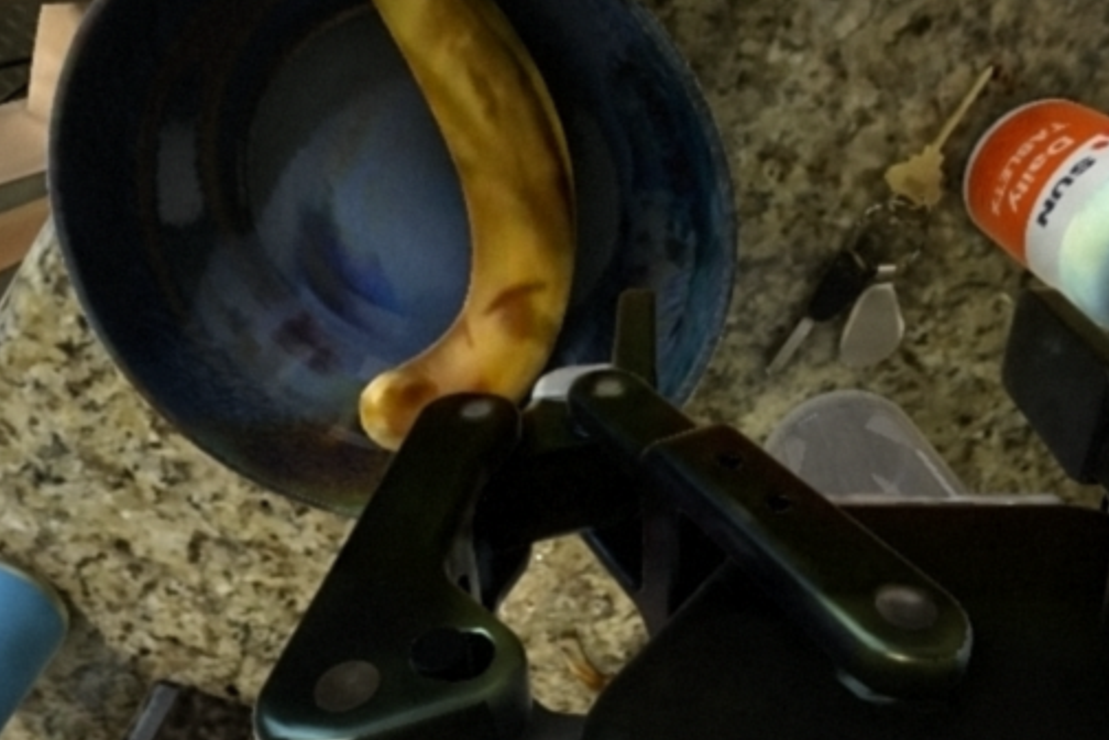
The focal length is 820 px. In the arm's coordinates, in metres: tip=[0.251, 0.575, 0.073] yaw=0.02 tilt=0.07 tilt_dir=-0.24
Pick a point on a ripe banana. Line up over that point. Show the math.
Ripe banana: pixel (515, 183)
Spot straight below the gripper: (724, 148)
Gap right in the image ≈ -0.068 m
Gap up in the image ≈ 0.002 m
Image right, in the arm's axes = (cos(yaw), sin(yaw)) = (cos(0.02), sin(0.02)) = (1.000, 0.020)
Image up, in the arm's axes = (-sin(yaw), cos(yaw)) = (-0.020, 1.000)
Move = gap right × image right + gap up × image up = -0.068 × (1.000, 0.020) + 0.002 × (-0.020, 1.000) = (-0.068, 0.001) m
Target = tip + move = (0.251, 0.575) + (-0.068, 0.001) = (0.183, 0.576) m
Distance to move = √((-0.068)² + 0.001²) = 0.068 m
Lined up already (within 0.02 m)? 0.068 ≥ 0.02, so no
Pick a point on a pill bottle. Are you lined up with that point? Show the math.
Pill bottle: pixel (1022, 181)
Spot straight below the gripper: (724, 148)
Gap right in the image ≈ 0.088 m
Gap up in the image ≈ -0.003 m
Image right, in the arm's axes = (cos(yaw), sin(yaw)) = (cos(0.02), sin(0.02)) = (1.000, 0.020)
Image up, in the arm's axes = (-sin(yaw), cos(yaw)) = (-0.020, 1.000)
Move = gap right × image right + gap up × image up = 0.088 × (1.000, 0.020) + (-0.003) × (-0.020, 1.000) = (0.088, -0.001) m
Target = tip + move = (0.251, 0.575) + (0.088, -0.001) = (0.339, 0.574) m
Distance to move = √(0.088² + (-0.001)²) = 0.088 m
Lined up (within 0.02 m)? 0.088 ≥ 0.02, so no
